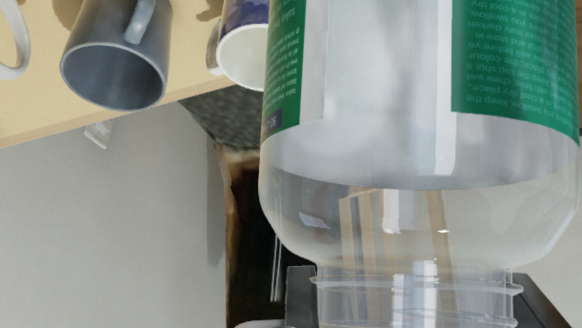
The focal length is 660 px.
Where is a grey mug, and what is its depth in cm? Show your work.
Location: (134, 38)
Opposite edges: (73, 26), (169, 58)
Span in the image = √((169 - 73)² + (58 - 26)²) = 101 px
Physical span ≈ 8.1 cm
Distance from the camera = focal length · physical span / span in the image = 660 · 8.1 / 101 = 52.9 cm
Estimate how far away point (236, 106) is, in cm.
121.8
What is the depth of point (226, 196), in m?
1.317
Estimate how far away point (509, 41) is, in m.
0.139
